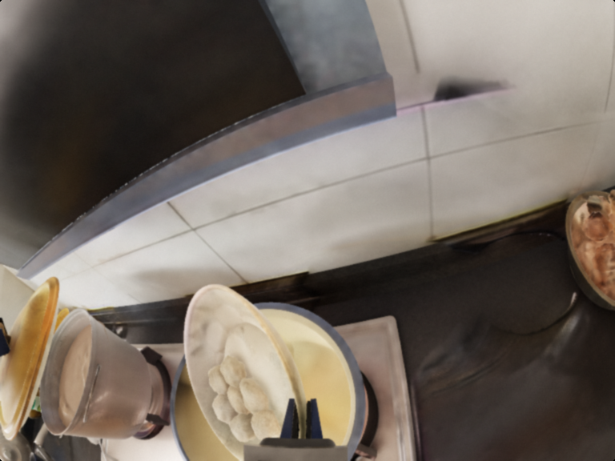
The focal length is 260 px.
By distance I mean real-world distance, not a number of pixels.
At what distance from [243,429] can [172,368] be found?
0.378 m

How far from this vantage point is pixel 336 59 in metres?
0.141

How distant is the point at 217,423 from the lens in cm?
20.8

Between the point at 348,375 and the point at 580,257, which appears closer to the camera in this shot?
the point at 348,375

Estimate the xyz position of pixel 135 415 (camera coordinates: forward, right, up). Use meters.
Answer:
(0.310, -0.298, -0.322)

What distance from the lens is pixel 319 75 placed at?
149mm

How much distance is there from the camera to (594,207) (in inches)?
9.38

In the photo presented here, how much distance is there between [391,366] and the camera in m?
0.336

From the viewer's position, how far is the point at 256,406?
18.1cm

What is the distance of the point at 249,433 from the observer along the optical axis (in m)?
0.182

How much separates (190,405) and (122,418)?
206 mm

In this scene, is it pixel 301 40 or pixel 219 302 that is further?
pixel 219 302

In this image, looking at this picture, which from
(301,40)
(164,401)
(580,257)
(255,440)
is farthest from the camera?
(164,401)

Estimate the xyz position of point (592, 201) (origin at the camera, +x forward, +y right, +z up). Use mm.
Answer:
(244, 460, 47)

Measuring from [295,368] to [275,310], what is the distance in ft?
0.412

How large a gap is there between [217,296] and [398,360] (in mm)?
275

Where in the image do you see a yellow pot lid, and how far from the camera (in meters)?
(37, 328), 0.143 meters

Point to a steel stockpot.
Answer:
(97, 400)

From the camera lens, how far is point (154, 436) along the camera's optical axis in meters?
0.359
